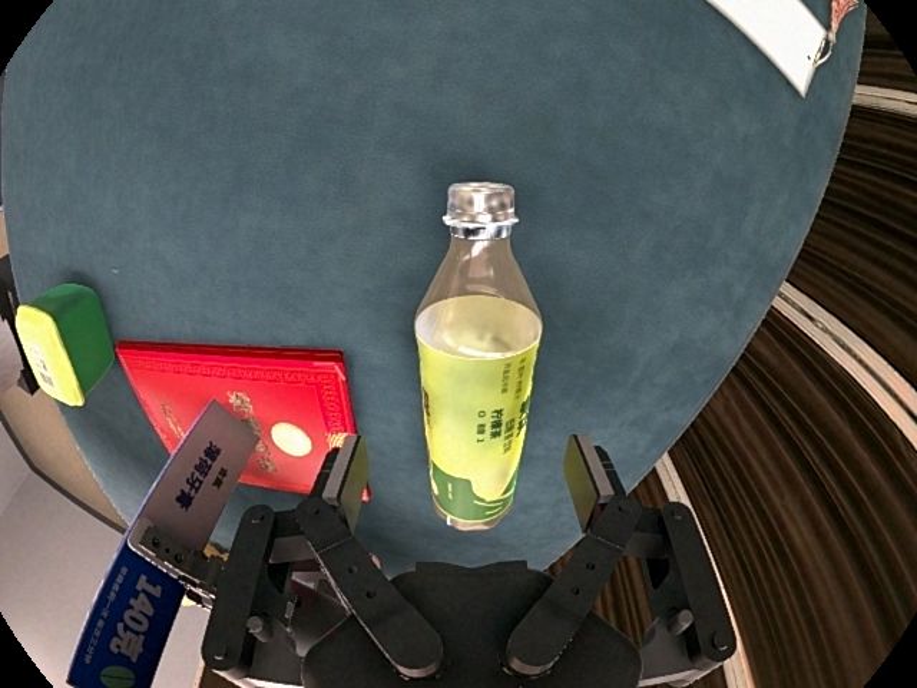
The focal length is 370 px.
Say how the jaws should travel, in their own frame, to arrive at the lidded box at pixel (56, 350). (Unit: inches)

Shift 11.8 in to the left, 1.4 in up and 0.6 in forward.

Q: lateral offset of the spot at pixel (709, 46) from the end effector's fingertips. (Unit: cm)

From here, 13.3 cm to the right.

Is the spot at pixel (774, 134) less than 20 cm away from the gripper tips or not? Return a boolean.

False

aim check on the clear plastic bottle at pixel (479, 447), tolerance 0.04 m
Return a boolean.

True

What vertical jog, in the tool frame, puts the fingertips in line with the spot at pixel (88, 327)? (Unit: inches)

In the gripper's own frame, the vertical correction needed to align with the spot at pixel (88, 327) is 1.5 in up.

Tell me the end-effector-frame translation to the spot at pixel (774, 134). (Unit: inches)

Measured from the fingertips in the tool frame, the spot at pixel (774, 134) lies 7.5 in to the right, 6.4 in up and 2.3 in forward.

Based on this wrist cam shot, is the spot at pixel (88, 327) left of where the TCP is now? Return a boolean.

True

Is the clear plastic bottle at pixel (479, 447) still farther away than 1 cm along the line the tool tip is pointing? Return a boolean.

True

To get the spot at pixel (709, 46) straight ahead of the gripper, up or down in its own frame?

In the gripper's own frame, the vertical direction toward the spot at pixel (709, 46) is up.

